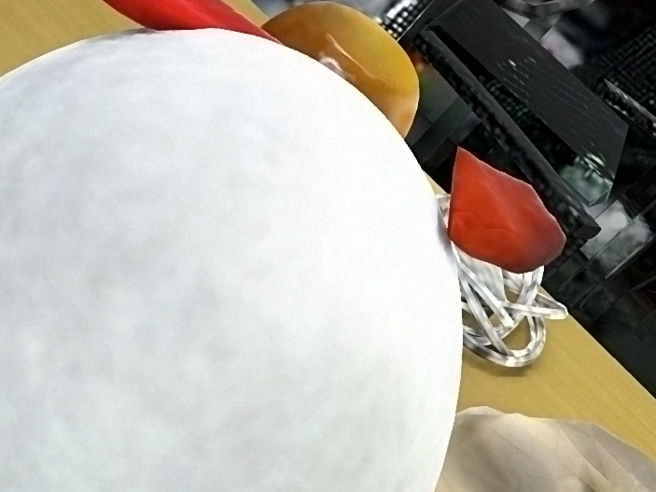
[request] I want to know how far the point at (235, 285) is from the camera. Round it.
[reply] 21 cm
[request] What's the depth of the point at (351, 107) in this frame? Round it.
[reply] 25 cm
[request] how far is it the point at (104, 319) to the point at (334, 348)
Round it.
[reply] 4 cm
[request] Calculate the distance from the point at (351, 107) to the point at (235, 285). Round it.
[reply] 6 cm
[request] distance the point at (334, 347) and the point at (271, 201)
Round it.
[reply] 3 cm
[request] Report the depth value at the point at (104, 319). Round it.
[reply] 21 cm
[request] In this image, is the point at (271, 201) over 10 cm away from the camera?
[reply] Yes
